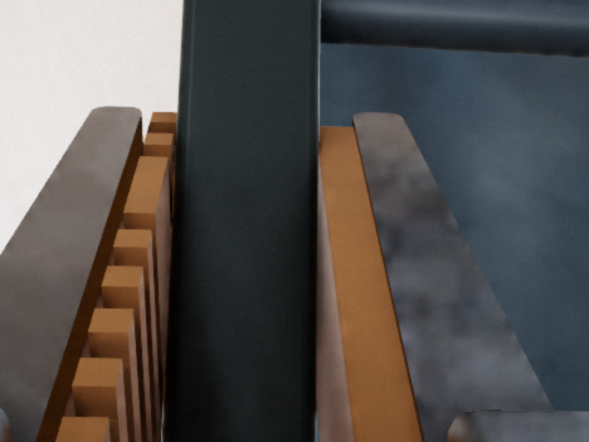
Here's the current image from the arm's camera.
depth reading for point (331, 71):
27.3 centimeters.
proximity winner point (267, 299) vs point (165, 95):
Point (267, 299).
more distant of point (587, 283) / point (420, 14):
Point (587, 283).
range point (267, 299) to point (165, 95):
22.3 centimeters.
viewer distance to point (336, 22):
7.0 centimeters.
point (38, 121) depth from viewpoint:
27.1 centimeters.
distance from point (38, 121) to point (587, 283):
17.8 centimeters.
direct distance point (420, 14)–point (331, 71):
20.6 centimeters.
